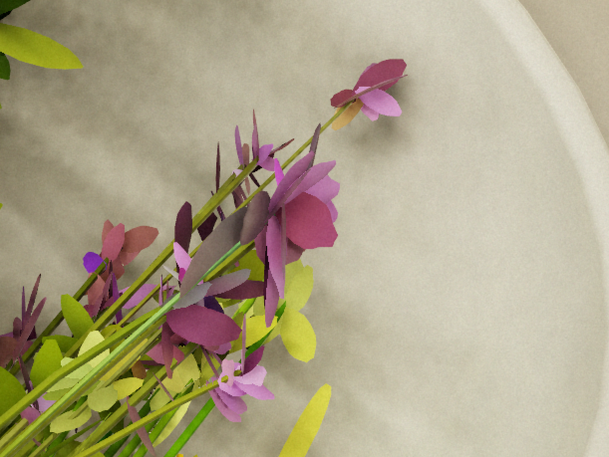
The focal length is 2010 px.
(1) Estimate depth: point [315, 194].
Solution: 0.331 m, roughly.
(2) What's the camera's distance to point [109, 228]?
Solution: About 0.415 m.
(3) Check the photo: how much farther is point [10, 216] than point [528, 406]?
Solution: Just about 0.103 m.
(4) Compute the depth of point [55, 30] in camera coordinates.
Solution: I'd estimate 0.499 m.
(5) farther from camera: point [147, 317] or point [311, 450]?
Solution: Point [311, 450] sits farther back.
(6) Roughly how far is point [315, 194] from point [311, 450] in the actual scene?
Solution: My estimate is 0.101 m.
